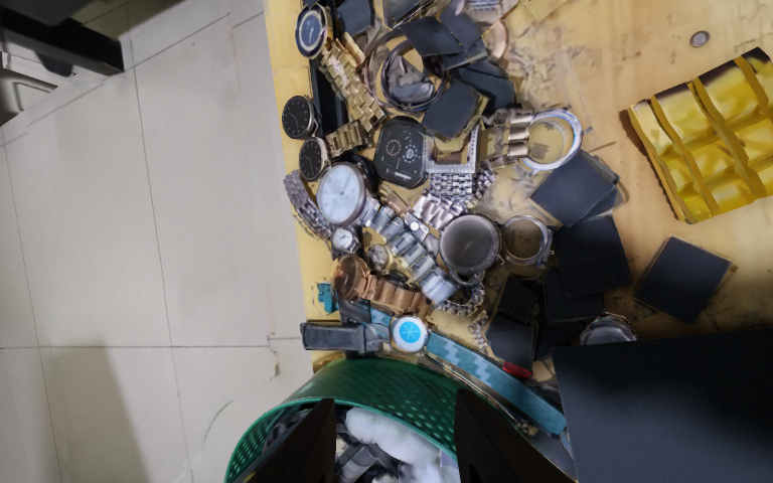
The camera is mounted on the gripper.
Check whether the end effector's approach axis comes within 4 centimeters of the grey-faced metal watch at pixel (461,244). True or false?
Answer:
False
Relative to my fingertips, how far to the side is pixel (605,249)? I need it in centimeters. Count right as positive.
Answer:
13.2
Where does the yellow compartment block at pixel (708,143) sit laterally compared with the fingertips? I need it in centimeters. Count right as positive.
Answer:
16.1
Which way and how far, horizontally and vertically, to line the fingers up with the large white-faced watch at pixel (340,199)? I need it in centimeters. Use signs: + is right and down.
Answer:
[-3.7, -2.1]
How far forward, along the gripper's axis, is the large white-faced watch at pixel (340,199) from the tips of the jaws? I need it in centimeters.
Answer:
18.3
my fingertips and the gold watch at pixel (361,100), less than 40 centimeters apart? True or false?
Answer:
True
How far to the side of the end effector does the rose gold watch at pixel (360,283) lie? I need it in centimeters. Count right as positive.
Answer:
-2.1
